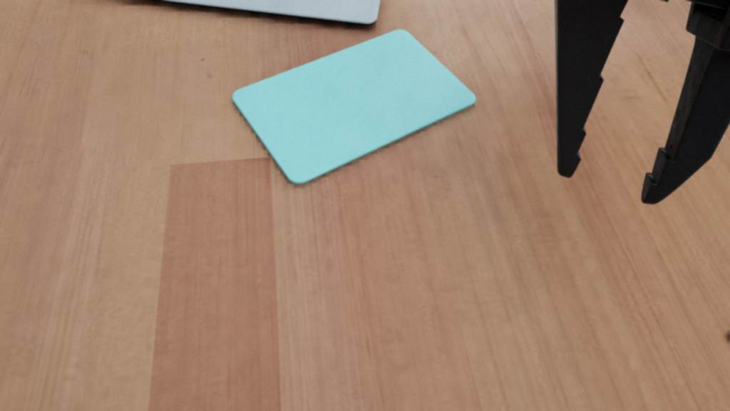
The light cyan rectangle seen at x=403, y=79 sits 11.3 in from the camera.
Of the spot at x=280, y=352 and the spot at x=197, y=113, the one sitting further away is the spot at x=197, y=113.
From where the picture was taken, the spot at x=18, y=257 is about 8.6 in away.
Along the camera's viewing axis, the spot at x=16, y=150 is 9.8 in out.
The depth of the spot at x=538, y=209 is 9.6 in.
